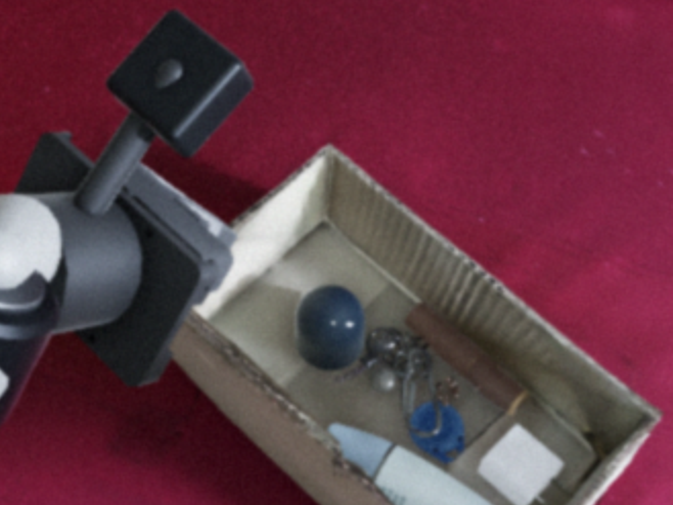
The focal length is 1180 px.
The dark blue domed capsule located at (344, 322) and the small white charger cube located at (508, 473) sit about 106 mm from each other.
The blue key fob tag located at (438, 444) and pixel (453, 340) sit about 54 mm from each other.
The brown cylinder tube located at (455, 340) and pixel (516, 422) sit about 51 mm from each other.
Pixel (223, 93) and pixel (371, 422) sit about 215 mm from each other.
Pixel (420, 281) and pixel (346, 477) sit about 128 mm from each other.
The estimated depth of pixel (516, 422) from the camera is 593 mm.
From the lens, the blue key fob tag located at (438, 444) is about 587 mm away.
